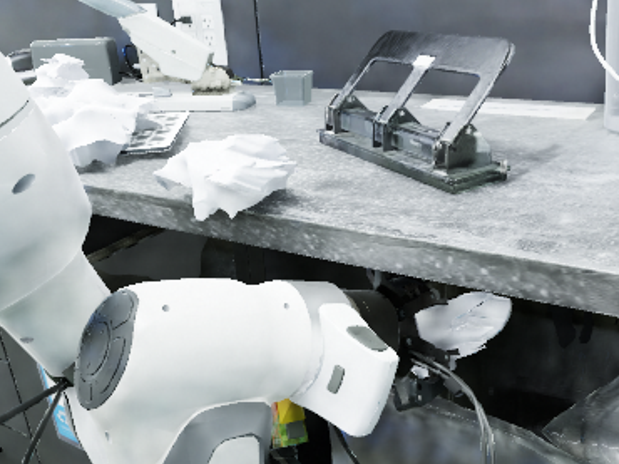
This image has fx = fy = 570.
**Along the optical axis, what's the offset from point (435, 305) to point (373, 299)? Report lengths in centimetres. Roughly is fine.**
-8 cm

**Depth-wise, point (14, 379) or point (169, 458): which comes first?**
Point (169, 458)

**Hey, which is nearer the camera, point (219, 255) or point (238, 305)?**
Point (238, 305)

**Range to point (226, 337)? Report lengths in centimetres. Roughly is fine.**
37 cm

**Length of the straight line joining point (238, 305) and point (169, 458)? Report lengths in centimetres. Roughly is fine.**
10 cm

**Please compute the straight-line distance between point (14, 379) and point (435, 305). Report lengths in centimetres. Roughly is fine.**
70 cm

